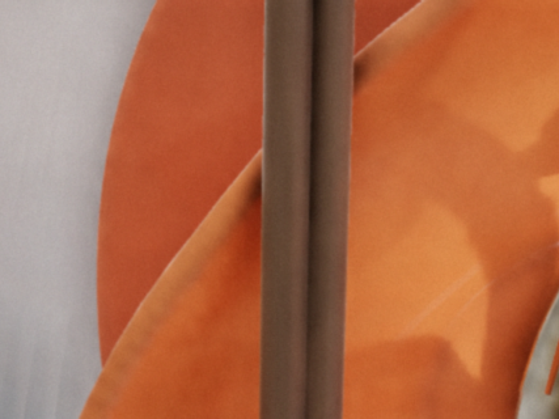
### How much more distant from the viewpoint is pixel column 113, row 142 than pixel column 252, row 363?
0.029 m

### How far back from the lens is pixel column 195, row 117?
0.119 m

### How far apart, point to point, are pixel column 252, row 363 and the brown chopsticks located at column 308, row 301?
0.034 m

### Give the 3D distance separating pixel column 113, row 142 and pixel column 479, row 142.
0.071 m

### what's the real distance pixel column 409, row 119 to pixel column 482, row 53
0.010 m

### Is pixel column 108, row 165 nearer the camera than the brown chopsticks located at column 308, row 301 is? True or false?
false

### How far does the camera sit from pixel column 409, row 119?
0.067 m

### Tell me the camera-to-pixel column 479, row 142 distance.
0.082 m

